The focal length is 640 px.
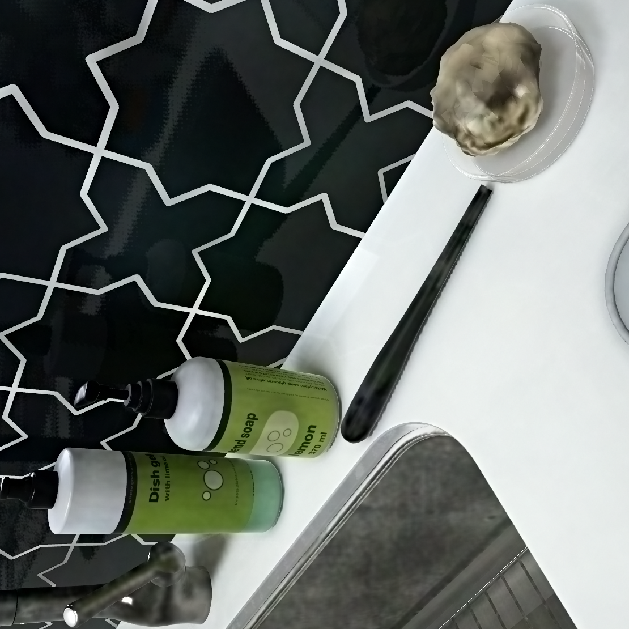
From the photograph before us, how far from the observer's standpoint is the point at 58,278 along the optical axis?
0.454 meters

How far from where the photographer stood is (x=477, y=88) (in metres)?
0.364

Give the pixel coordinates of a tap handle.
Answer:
(161, 570)

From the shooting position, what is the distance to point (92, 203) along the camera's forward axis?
0.424 meters

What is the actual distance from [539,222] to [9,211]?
329 mm

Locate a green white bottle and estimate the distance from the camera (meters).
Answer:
(214, 413), 0.440 meters

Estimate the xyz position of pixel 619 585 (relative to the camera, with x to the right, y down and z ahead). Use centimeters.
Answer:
(14.2, 12.7, 29.6)

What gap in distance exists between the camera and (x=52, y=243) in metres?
0.435

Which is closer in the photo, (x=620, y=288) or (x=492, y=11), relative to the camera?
(x=620, y=288)

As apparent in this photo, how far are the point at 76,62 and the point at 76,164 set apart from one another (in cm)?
6.4

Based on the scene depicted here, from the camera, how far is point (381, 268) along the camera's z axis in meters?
0.491

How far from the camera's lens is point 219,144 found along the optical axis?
0.426m

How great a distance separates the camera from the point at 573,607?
313mm

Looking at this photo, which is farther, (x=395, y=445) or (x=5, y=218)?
(x=395, y=445)

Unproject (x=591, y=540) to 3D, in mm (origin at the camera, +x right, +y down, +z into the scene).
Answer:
(136, 111, 312)

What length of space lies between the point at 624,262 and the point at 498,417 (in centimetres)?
11.2

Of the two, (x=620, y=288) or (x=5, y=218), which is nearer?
(x=620, y=288)

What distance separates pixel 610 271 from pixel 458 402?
0.125 m

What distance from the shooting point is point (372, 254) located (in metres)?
0.504
